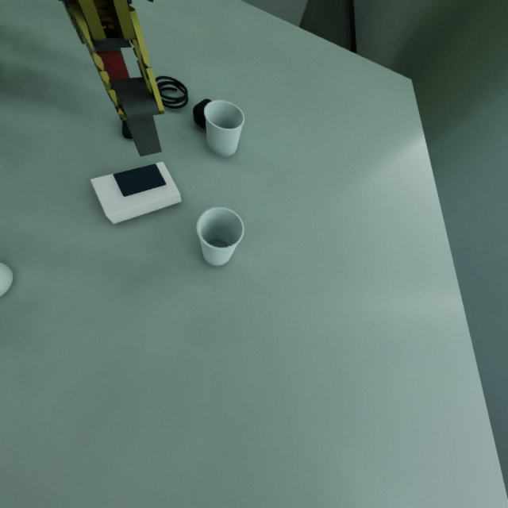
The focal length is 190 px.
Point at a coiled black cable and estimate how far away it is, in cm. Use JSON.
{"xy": [186, 94], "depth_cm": 37.5}
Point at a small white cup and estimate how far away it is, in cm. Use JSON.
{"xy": [221, 118], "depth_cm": 36.0}
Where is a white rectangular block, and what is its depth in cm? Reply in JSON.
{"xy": [147, 200], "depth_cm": 28.5}
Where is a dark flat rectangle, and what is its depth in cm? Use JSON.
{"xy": [155, 178], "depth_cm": 29.4}
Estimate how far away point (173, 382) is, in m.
0.243
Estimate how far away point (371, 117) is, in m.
0.537
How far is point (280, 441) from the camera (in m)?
0.249
